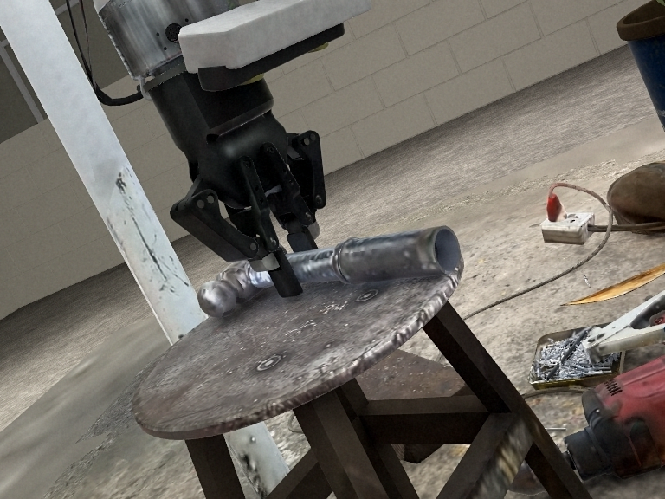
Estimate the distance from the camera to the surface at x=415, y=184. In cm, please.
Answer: approx. 225.4 centimeters
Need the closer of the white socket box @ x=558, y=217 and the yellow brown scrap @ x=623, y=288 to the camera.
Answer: the yellow brown scrap
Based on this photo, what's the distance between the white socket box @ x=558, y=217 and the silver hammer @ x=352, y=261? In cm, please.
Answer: approx. 66.9 centimeters
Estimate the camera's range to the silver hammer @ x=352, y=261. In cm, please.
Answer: approx. 44.4 centimeters
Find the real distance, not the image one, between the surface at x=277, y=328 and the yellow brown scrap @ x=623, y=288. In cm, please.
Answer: approx. 60.0 centimeters
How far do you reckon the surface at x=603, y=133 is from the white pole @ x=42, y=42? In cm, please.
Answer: approx. 148.8 centimeters
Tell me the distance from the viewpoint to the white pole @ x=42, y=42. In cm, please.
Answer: approx. 61.3 centimeters
